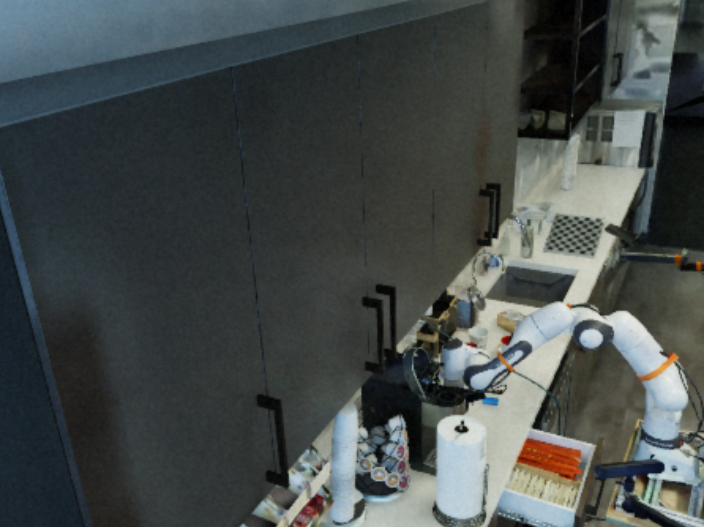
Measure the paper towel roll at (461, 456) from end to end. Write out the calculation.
Real span ~ 31.7 cm
Opposite edges: (460, 518), (462, 415)
Span in the image = sqrt((462 - 460)**2 + (518 - 415)**2) = 103 px
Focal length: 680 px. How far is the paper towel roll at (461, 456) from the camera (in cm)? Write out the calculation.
Distance from the camera = focal length * real span / span in the image = 680 * 31.7 / 103 = 209.3 cm
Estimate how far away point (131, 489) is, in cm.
107.8
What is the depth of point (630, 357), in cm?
225.5
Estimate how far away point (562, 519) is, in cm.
226.2
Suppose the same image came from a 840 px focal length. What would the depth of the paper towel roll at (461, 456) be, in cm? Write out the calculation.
Distance from the camera = focal length * real span / span in the image = 840 * 31.7 / 103 = 258.5 cm
